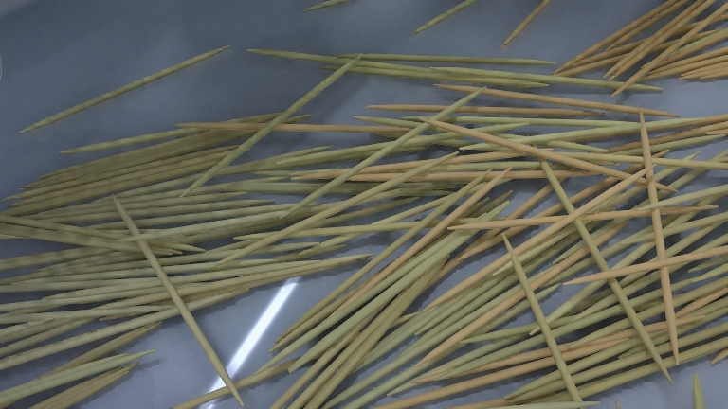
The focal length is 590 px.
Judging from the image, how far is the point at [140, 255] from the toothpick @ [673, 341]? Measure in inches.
~4.5 in
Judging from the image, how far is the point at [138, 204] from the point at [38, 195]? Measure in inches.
~1.1 in
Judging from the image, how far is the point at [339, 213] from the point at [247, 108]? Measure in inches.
~1.7 in
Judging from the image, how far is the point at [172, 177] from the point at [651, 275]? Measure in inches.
~4.5 in
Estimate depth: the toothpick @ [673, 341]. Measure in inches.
~4.5 in
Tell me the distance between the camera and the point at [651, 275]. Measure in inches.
~4.9 in
